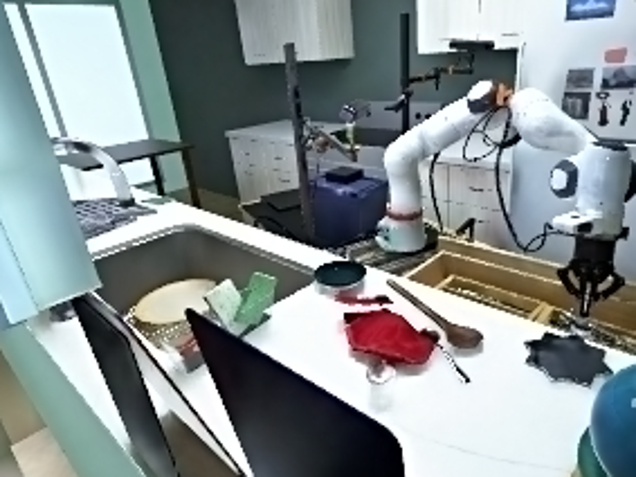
- Are the camera and the spot at <394, 343> less than 1000 mm apart?
[A] No [B] Yes
- B
- Camera distance of the spot at <117, 421>?
[A] 243 mm [B] 421 mm [C] 730 mm
- C
- Tell me the distance from the camera to the dark trivet at <578, 356>.
[A] 368 mm [B] 692 mm
- B
- Taking the red cloth at <412, 345> as the closer one, how much farther is the spot at <439, 3>?
[A] 1426 mm [B] 666 mm
- A
- What depth would a depth sensor at the camera report for the spot at <203, 277>?
[A] 1663 mm [B] 4761 mm [C] 8054 mm [D] 2814 mm
- A
- What's the camera's distance to the spot at <497, 428>?
[A] 598 mm [B] 305 mm [C] 155 mm [D] 1174 mm
- A
- Say the depth of the spot at <401, 246>.
[A] 1507 mm [B] 3116 mm [C] 729 mm [D] 6440 mm
- A
- What's the distance from my viewpoint to the spot at <14, 142>?
[A] 348 mm [B] 502 mm
- A
